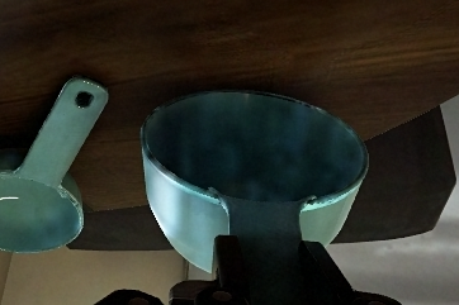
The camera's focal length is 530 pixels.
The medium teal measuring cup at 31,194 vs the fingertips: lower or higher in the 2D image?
Higher

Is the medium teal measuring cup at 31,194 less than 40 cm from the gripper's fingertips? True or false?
True

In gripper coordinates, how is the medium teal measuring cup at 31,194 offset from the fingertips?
Left by 12.7 cm; down by 3.8 cm; forward by 18.9 cm

